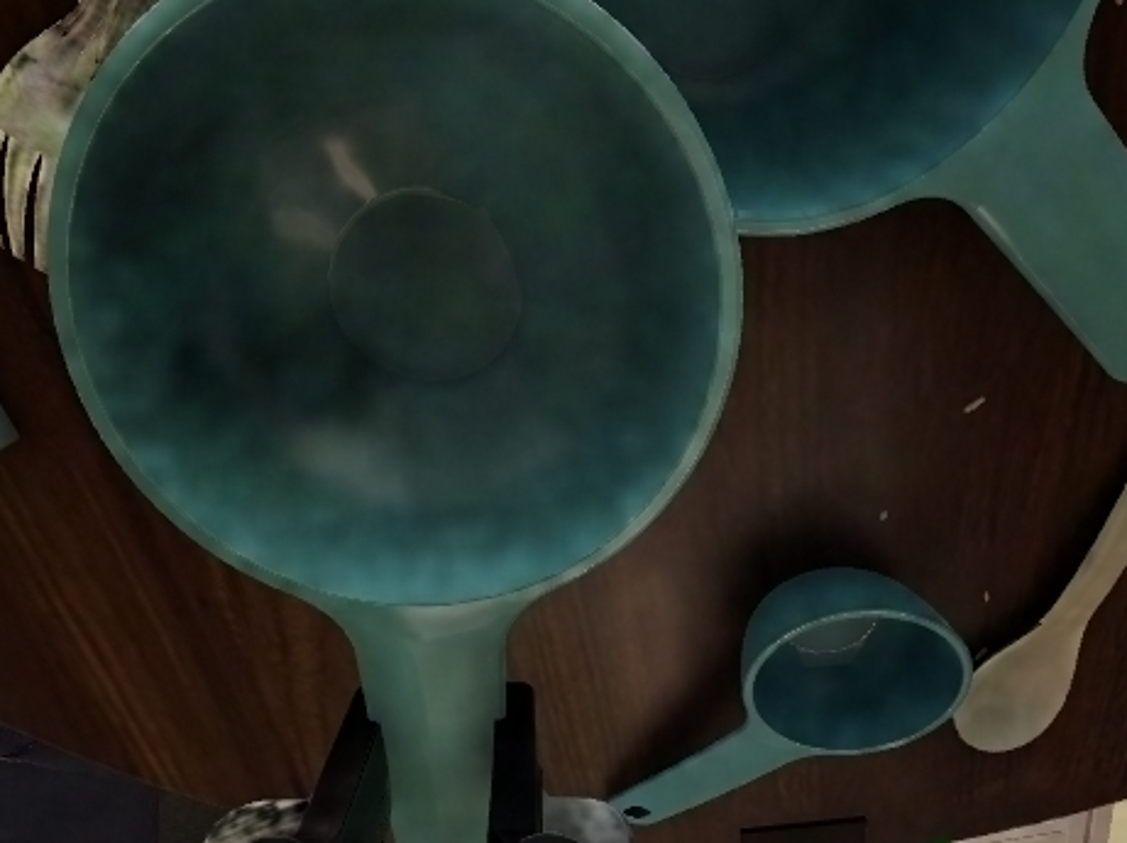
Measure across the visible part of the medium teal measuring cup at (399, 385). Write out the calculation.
True size ≈ 8.2 cm
Edges: (188, 534), (717, 163)
Size in the image = √((717 − 188)² + (534 − 163)²) = 646 px
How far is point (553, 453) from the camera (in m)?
0.113
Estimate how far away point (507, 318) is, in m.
0.114
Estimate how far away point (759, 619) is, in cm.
20.3
